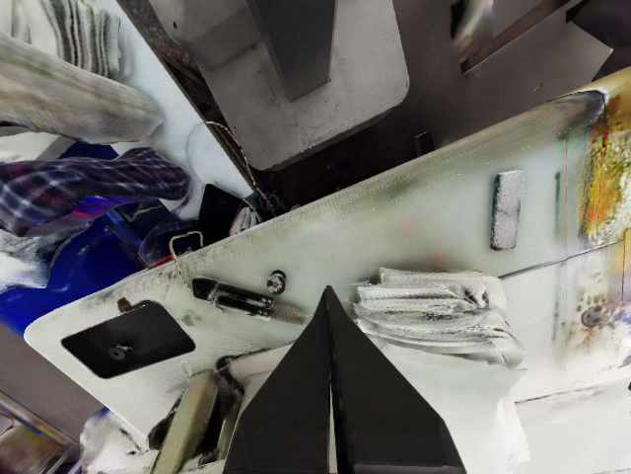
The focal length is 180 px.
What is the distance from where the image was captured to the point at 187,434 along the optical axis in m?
0.16

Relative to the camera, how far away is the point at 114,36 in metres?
0.29

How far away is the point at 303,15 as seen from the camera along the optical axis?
9.94 inches

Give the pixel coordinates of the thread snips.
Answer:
[279,311]

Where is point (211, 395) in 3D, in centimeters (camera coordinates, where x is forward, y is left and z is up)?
(18.8, 10.7, -16.3)

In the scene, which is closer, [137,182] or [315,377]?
[315,377]

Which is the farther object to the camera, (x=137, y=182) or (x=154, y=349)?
(x=137, y=182)

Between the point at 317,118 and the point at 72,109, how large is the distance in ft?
1.50

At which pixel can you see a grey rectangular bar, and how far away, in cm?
(501,227), 13.4 cm

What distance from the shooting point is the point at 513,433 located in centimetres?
19.0

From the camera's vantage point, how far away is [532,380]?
0.19 m

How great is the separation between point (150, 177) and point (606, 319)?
56.8 centimetres

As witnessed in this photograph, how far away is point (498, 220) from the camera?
0.13 meters

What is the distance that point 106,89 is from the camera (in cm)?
27.1

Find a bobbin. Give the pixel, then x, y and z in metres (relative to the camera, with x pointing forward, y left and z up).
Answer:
[273, 286], at (0.152, 0.035, -0.042)

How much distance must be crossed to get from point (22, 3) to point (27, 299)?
32.44 inches

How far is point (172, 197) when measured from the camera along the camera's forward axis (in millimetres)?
339

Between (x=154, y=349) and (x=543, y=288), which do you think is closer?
(x=543, y=288)

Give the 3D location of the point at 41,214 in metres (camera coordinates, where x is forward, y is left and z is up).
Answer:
(0.188, 0.281, 0.023)

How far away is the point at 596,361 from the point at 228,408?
38.1cm
